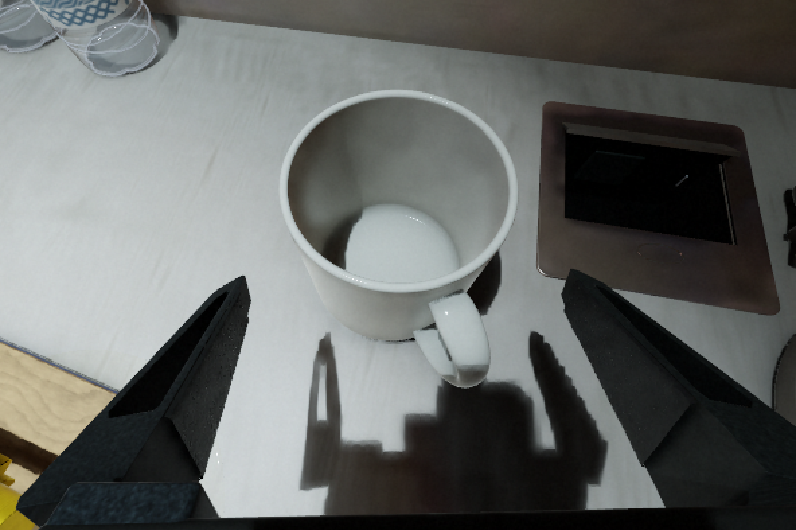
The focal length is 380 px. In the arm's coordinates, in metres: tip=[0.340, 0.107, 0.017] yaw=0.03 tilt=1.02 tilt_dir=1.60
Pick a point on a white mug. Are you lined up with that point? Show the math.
White mug: at (410, 262)
Where the gripper would land if it went straight down: (386, 347)
Offset right in the image ≈ 0.015 m
Offset up in the image ≈ 0.049 m
Image right, in the arm's axes = (cos(yaw), sin(yaw)) = (cos(0.03), sin(0.03)) = (1.000, 0.030)
Image up, in the arm's axes = (-sin(yaw), cos(yaw)) = (-0.030, 1.000)
Move = offset right × image right + offset up × image up = 0.015 × (1.000, 0.030) + 0.049 × (-0.030, 1.000) = (0.014, 0.049) m
Goal = tip + move = (0.340, 0.107) + (0.014, 0.049) = (0.354, 0.156) m
Length of the move = √(0.014² + 0.049²) = 0.051 m
Lined up (within 0.02 m)? 0.051 ≥ 0.02, so no
